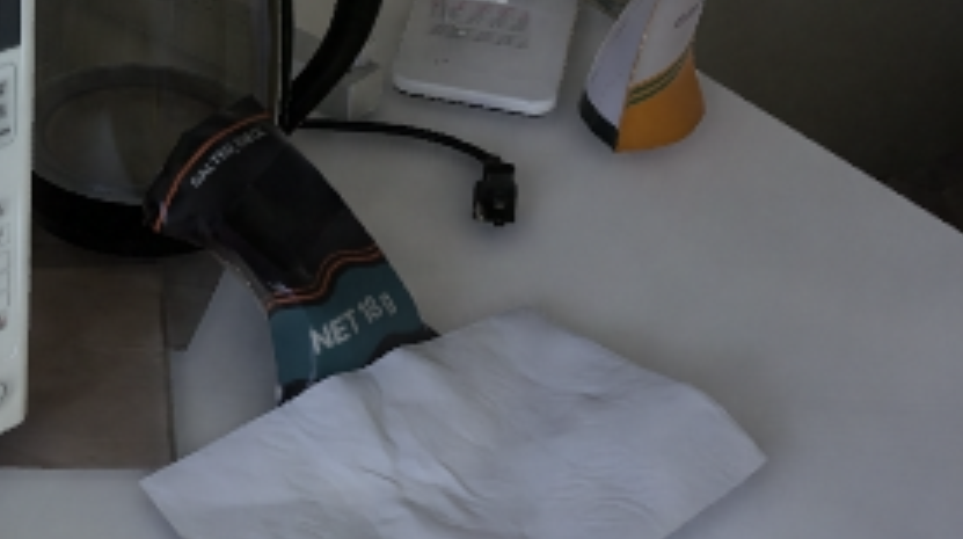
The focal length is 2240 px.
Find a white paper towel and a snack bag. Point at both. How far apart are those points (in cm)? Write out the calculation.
White paper towel: pixel (439, 502), depth ≈ 111.8 cm
Snack bag: pixel (286, 238), depth ≈ 118.0 cm
Gap in the image plane ≈ 14.8 cm
Depth gap = 118.0 − 111.8 = 6.2 cm
Distance = √(gap in the image plane² + depth gap²) = √(14.8² + 6.2²) = 16.0 cm
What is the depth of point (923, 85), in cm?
229.7
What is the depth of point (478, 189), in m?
1.33
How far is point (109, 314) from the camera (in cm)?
123.4
